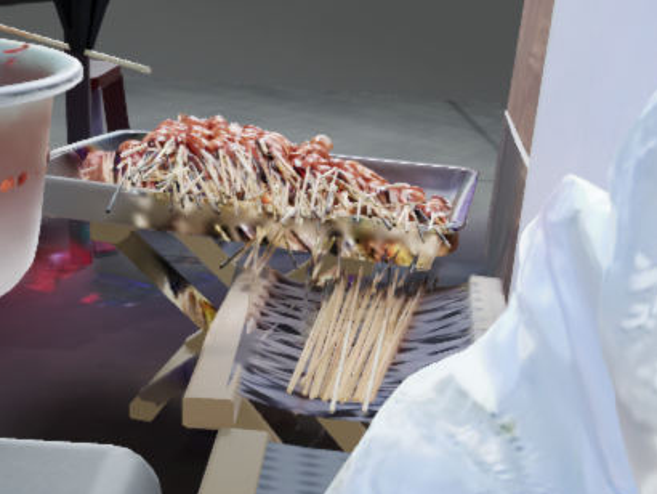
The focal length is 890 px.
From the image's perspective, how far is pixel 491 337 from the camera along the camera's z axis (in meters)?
0.471

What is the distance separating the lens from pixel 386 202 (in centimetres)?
93.0

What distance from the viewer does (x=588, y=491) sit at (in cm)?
39.1

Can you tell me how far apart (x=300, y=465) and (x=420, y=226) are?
0.371 metres

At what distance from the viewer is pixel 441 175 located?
3.805 ft

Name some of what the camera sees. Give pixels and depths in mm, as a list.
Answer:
- stool (170,379): 1033 mm

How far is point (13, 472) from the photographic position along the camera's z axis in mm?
566

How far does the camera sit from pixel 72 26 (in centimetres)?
58.5

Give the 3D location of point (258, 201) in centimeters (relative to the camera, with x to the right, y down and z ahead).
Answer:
(-6.5, -4.0, 83.9)

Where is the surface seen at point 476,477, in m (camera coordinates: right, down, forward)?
(0.074, 0.115, 0.432)

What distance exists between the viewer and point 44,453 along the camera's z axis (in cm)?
59.2

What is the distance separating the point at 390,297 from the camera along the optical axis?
793 millimetres
